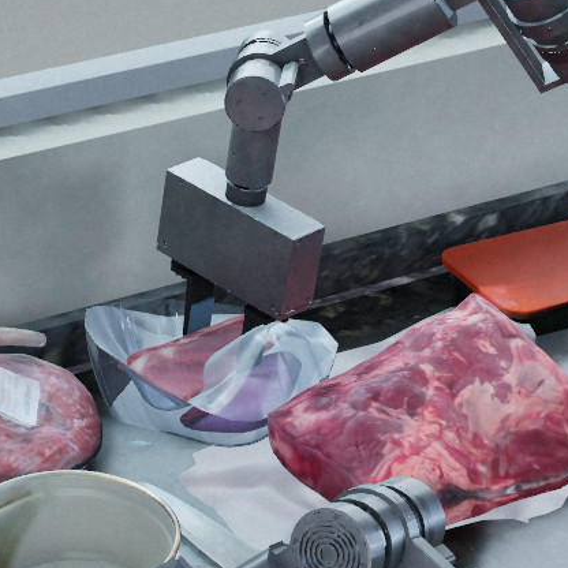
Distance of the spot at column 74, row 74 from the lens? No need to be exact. 229 centimetres
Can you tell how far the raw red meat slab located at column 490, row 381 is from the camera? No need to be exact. 215 centimetres
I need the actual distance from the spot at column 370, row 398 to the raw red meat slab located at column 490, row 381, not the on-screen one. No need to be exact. 11 centimetres
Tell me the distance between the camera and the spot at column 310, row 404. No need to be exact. 213 centimetres
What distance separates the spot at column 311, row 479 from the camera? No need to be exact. 210 centimetres
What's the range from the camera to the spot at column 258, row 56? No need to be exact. 208 centimetres
